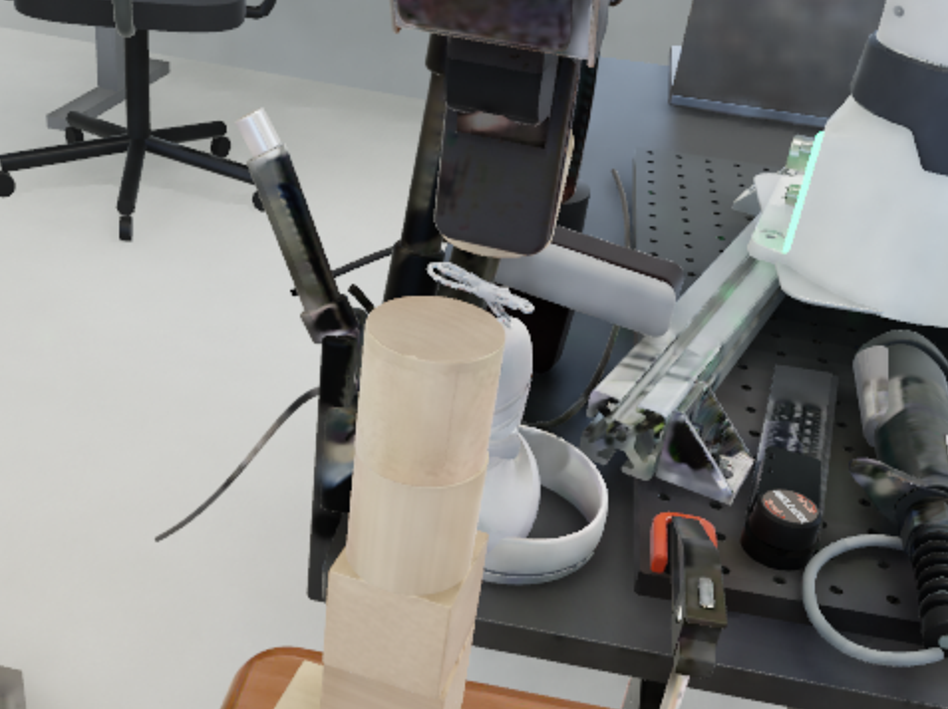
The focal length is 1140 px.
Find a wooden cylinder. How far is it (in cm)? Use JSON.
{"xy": [418, 392], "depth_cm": 22.2}
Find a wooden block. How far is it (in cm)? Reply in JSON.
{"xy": [376, 626], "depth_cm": 26.1}
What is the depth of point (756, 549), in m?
0.525
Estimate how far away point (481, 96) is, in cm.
18.8
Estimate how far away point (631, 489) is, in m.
0.590
